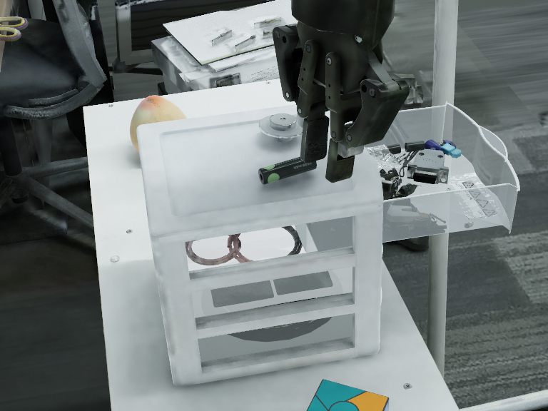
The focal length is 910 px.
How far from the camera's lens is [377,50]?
63.5cm

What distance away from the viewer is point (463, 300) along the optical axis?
206.9 centimetres

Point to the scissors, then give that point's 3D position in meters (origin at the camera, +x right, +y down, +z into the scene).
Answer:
(11, 28), at (-0.477, -0.321, 1.650)

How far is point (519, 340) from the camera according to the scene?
1.96m

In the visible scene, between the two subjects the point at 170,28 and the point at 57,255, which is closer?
the point at 170,28

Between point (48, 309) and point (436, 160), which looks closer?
point (436, 160)

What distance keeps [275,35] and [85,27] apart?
65.88 inches

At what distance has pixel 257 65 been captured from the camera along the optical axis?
1.73 metres

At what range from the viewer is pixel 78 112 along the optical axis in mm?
2604

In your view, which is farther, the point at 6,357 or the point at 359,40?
the point at 6,357

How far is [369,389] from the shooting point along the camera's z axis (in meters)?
0.81

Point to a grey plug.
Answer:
[434,160]

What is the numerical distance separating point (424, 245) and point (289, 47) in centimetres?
158.5

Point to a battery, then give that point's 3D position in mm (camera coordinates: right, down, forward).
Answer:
[280,172], at (6, -28, 767)

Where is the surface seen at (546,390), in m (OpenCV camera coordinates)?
(0.538, 0.365, 1.788)

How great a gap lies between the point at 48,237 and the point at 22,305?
25.0 centimetres

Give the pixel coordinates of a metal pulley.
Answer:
(287, 128)

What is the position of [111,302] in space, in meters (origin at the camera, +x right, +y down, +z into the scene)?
(-0.165, 0.099, 0.920)

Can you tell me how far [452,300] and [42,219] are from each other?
107.1cm

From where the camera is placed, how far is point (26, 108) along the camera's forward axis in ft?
6.23

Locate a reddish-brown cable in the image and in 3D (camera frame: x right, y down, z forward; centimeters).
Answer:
(234, 252), at (-3.8, 4.5, 86.4)

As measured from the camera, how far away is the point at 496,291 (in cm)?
208.7
